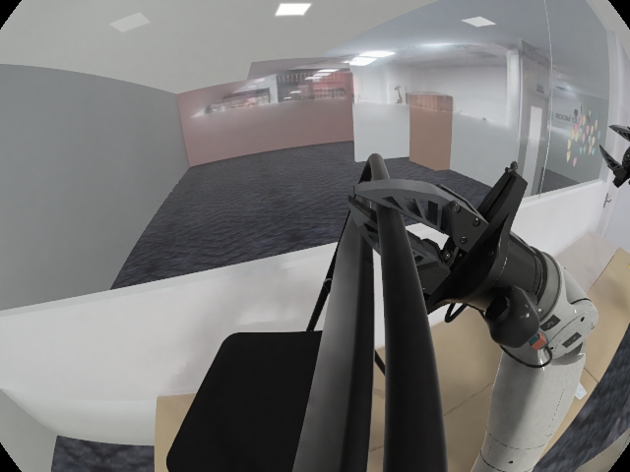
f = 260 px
[request] What's the 3D distance point <256, 451> to the black seat at <285, 404>?
[reply] Roughly 4.0 inches.
[request] Next, the distance between point <557, 385> and point <210, 440>.
[reply] Roughly 20.0 inches.
[request] Point <557, 385> vs the black seat at <285, 404>: is the first one farther from the camera? (yes/no)
[reply] No.
